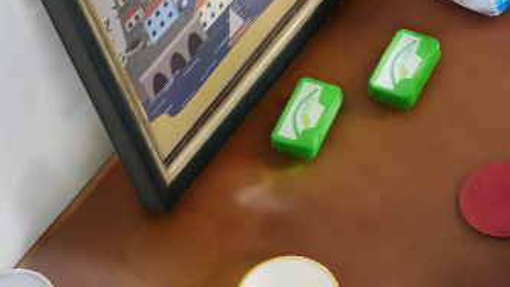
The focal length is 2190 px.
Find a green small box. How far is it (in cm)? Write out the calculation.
Position in the image: (300, 141)
Opposite edges: (284, 107), (328, 128)
Size in pixels = √((328 - 284)² + (128 - 107)²) = 49 px
Physical size ≈ 5.1 cm
Depth = focal length · physical size / size in pixels = 2190 · 5.1 / 49 = 227.9 cm
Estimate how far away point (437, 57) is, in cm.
231.1
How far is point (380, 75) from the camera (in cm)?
228.7
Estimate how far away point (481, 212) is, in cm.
219.5
